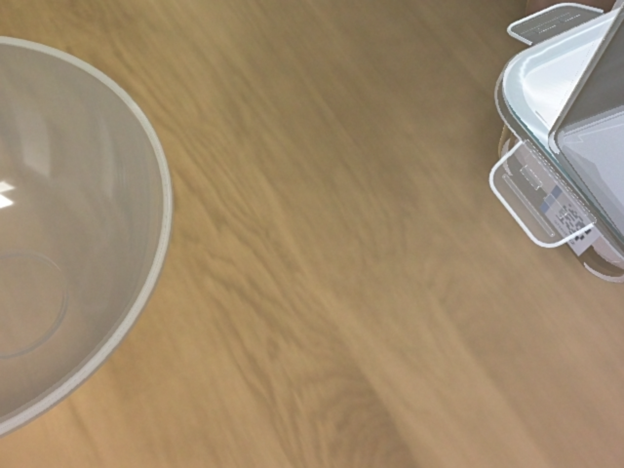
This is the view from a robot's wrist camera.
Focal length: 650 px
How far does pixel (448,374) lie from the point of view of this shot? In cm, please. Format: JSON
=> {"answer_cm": 29.4}
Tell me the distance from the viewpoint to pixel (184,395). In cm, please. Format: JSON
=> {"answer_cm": 28.1}
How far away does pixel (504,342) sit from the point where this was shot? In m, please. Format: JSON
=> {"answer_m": 0.303}
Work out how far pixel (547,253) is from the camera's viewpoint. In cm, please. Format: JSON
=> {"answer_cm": 32.7}
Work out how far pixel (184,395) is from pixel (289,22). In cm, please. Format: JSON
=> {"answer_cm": 22.7}
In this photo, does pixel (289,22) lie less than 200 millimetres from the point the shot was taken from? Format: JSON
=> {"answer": false}
